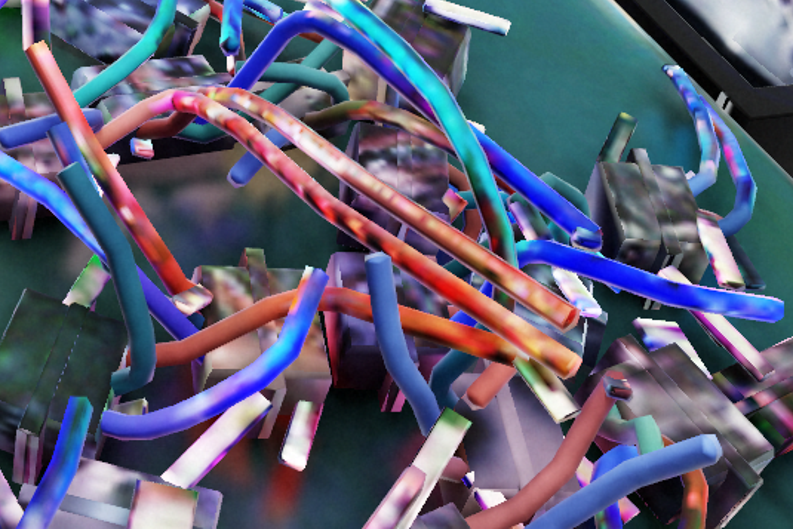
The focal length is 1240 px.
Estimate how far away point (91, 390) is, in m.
0.17
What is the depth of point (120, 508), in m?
0.15
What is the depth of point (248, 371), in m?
0.16
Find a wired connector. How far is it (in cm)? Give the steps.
Position in the image: (645, 236)
Endpoints: (587, 187), (751, 174)
Apparent span = √((751 − 587)² + (187 − 174)²) = 165 px
True span ≈ 3.0 cm
Depth = focal length × true span / apparent span = 1240 × 3.0 / 165 = 22.5 cm
